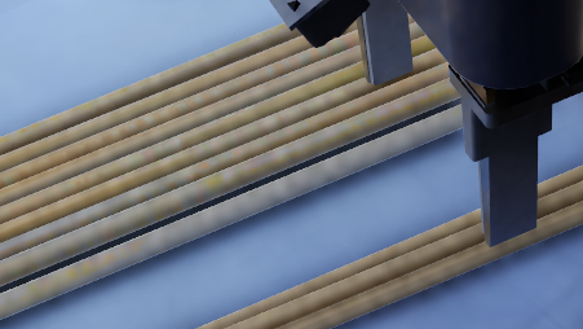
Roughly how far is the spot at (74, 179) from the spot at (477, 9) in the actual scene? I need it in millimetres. approximately 258mm
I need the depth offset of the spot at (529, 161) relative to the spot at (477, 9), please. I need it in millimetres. approximately 82mm
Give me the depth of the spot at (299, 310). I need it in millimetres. approximately 607mm
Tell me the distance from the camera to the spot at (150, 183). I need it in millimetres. approximately 665mm
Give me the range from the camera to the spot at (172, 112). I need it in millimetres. approximately 694mm
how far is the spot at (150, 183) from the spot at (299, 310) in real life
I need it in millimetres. approximately 97mm
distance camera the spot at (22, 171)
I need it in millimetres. approximately 680mm
